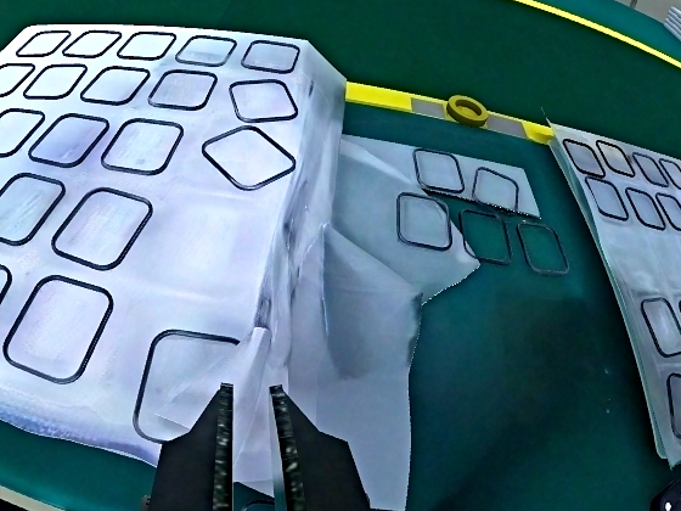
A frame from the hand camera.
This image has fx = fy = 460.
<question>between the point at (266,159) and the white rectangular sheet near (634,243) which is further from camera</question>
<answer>The white rectangular sheet near (634,243).</answer>
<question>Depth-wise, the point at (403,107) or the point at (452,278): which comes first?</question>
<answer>The point at (452,278).</answer>
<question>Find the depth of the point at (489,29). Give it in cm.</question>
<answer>55.3 centimetres.</answer>
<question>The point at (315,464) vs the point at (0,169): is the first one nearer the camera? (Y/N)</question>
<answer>Y.</answer>
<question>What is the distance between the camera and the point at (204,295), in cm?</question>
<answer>17.2 centimetres.</answer>
